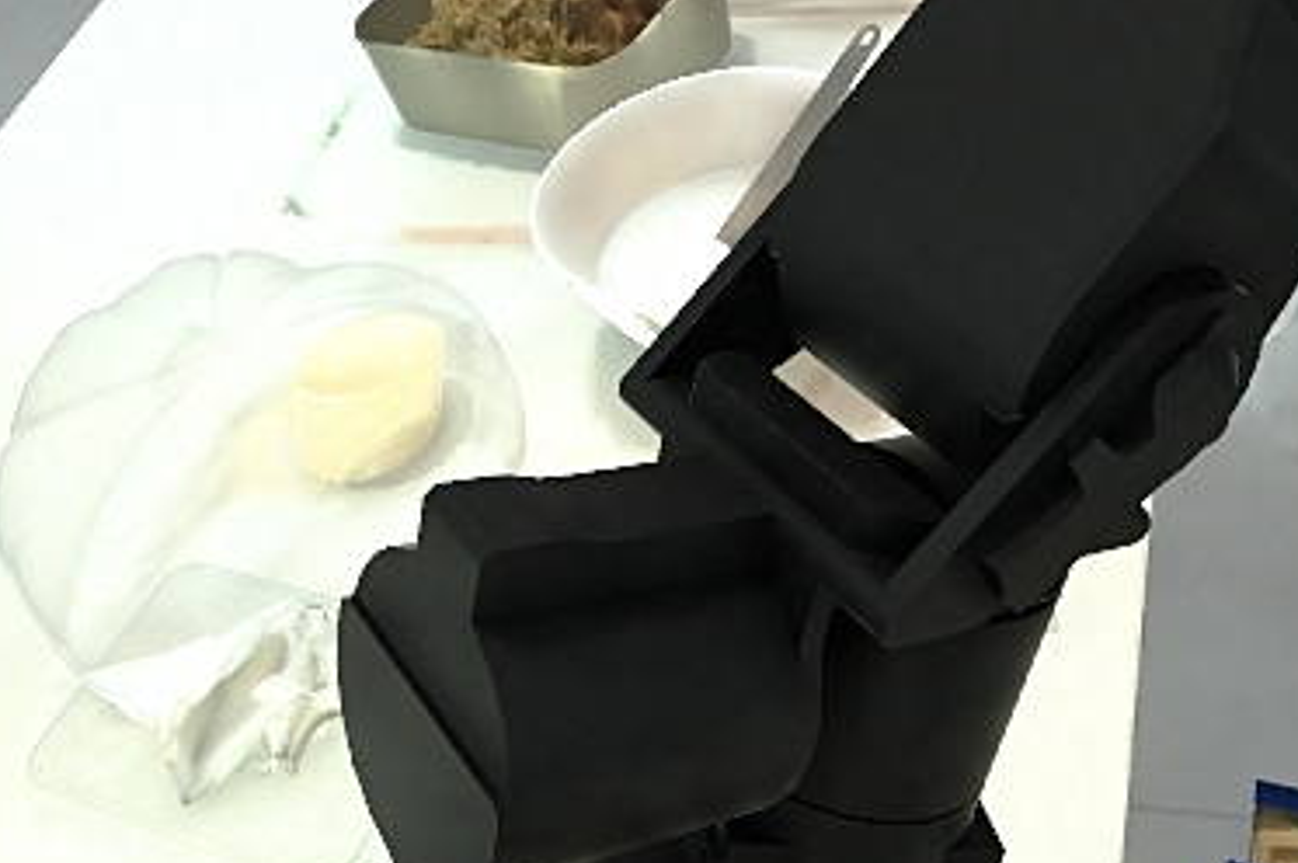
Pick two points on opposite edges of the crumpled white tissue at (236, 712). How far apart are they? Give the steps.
Real size ≈ 5.0 cm
Edges: (210, 654), (265, 775)
Size in the image = √((265 − 210)² + (775 − 654)²) = 133 px
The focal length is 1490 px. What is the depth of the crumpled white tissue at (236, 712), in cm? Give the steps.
Distance = focal length × real size ÷ size in the image = 1490 × 5.0 ÷ 133 = 56.0 cm
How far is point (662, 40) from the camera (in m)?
0.71
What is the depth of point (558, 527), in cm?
21.6
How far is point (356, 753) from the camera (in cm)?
25.4
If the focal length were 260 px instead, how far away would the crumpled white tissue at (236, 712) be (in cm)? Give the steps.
Distance = focal length × real size ÷ size in the image = 260 × 5.0 ÷ 133 = 9.8 cm
